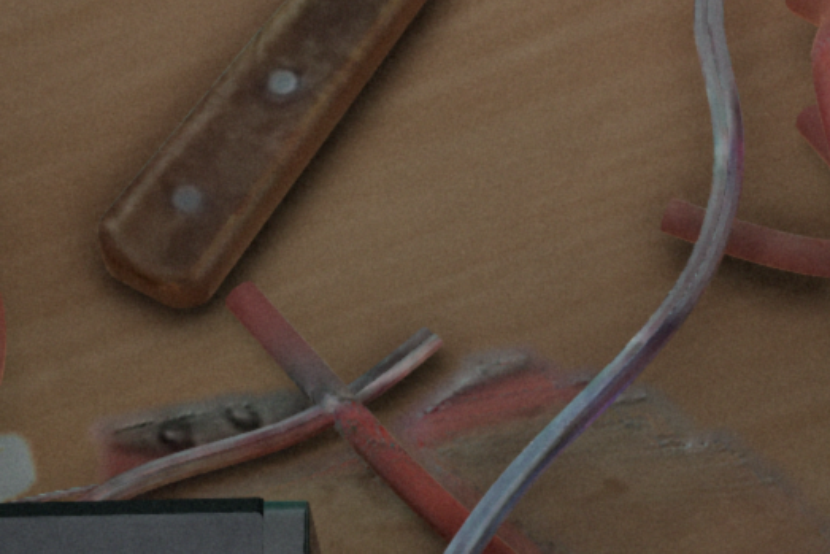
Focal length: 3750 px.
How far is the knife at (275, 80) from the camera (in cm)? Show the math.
Real size ≈ 2.5 cm
Edge pixels: (238, 53), (336, 125)
Size in the image = √((336 − 238)² + (125 − 53)²) = 122 px
Depth = focal length × real size / size in the image = 3750 × 2.5 / 122 = 76.8 cm
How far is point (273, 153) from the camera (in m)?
0.76
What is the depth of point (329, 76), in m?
0.77
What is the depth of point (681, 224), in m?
0.75
